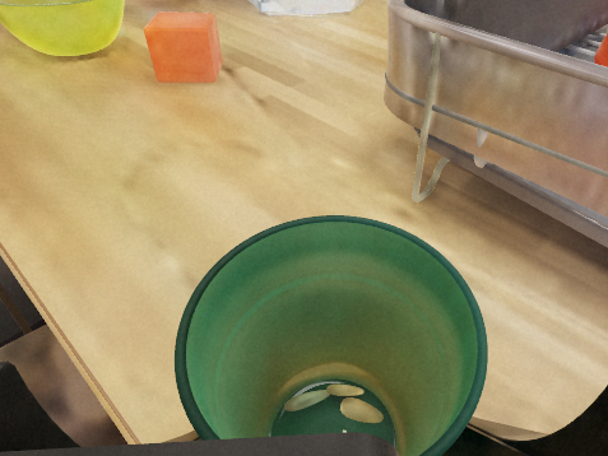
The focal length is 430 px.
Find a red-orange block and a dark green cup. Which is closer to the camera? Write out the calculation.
Red-orange block: pixel (168, 32), depth: about 37.6 cm
Dark green cup: pixel (251, 344), depth: about 14.0 cm
Depths: 14.0 < 37.6
Closer to the camera: dark green cup
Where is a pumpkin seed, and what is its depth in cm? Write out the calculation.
Location: (358, 409)
Edge pixels: (341, 402), (379, 421)
Apparent size = sqrt((379 - 341)^2 + (421 - 402)^2) = 42 px
True size: about 1.6 cm
Depth = focal length * true size / apparent size = 430 * 1.6 / 42 = 16.4 cm
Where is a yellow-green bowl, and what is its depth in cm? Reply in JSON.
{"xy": [97, 3], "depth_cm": 40.7}
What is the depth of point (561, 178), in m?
0.204
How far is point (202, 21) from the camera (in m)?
0.394
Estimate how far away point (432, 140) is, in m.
0.260
